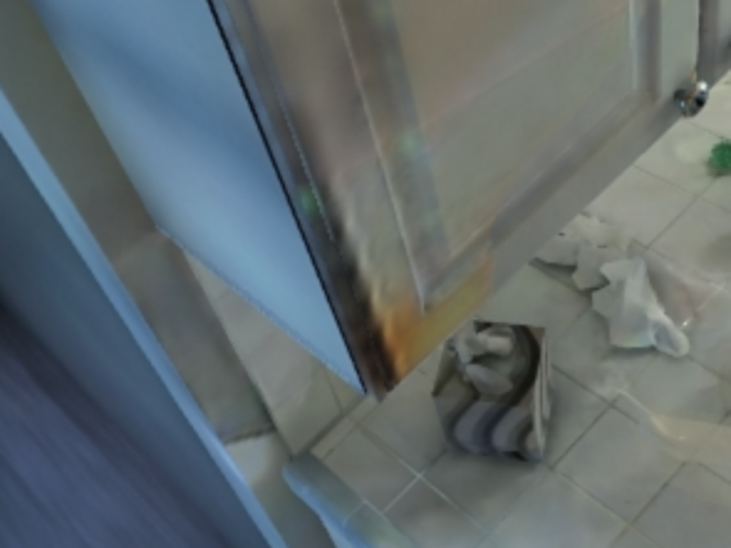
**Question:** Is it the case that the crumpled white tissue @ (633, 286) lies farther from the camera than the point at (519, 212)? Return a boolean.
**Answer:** True

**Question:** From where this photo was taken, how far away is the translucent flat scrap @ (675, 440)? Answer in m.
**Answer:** 1.25 meters

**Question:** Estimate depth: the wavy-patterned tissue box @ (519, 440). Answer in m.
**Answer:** 1.24 meters

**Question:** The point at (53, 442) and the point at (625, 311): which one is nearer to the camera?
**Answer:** The point at (625, 311)

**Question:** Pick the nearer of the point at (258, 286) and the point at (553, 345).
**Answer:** The point at (258, 286)

